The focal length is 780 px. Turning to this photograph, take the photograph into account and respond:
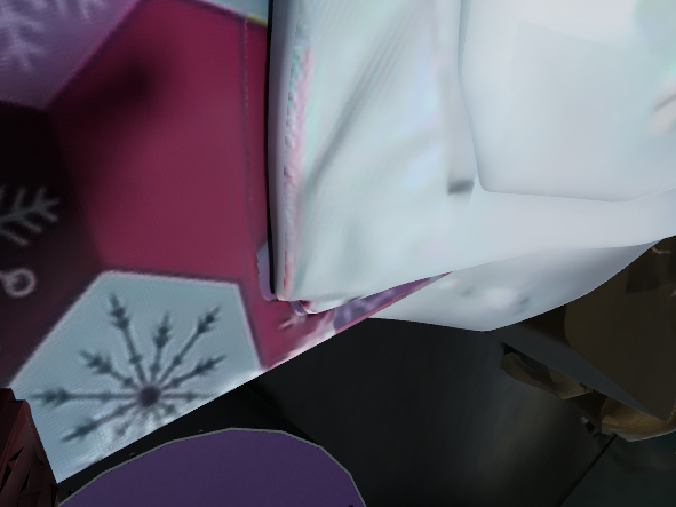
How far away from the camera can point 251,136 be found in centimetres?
29.7

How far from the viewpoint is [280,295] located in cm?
31.4

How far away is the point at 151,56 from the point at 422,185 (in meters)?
0.12

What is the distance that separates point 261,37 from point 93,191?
0.08 meters

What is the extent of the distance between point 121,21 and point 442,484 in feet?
4.91

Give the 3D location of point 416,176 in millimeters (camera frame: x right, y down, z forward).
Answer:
(31, -30, 311)

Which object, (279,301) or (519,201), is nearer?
(279,301)

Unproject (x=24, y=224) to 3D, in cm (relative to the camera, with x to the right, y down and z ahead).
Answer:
(-10.3, -0.9, 25.6)

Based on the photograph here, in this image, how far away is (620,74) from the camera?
31.2cm

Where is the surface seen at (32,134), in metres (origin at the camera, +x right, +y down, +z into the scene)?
(-0.098, -0.038, 0.250)

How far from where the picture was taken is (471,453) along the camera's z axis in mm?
1650

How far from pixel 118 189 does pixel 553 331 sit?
0.61 meters

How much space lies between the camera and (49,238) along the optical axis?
262 mm

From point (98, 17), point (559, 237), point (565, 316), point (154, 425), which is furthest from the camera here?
point (565, 316)

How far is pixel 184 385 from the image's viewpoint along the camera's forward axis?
1.012 ft

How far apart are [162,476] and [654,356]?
22.25 inches

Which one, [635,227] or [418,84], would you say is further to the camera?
[635,227]

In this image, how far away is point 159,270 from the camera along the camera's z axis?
11.38 inches

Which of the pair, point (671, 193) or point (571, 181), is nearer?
point (571, 181)

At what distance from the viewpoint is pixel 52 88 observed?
0.821ft

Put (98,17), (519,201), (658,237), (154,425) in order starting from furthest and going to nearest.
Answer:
(658,237), (519,201), (154,425), (98,17)

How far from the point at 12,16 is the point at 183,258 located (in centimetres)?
10.1

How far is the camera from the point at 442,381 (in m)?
1.53
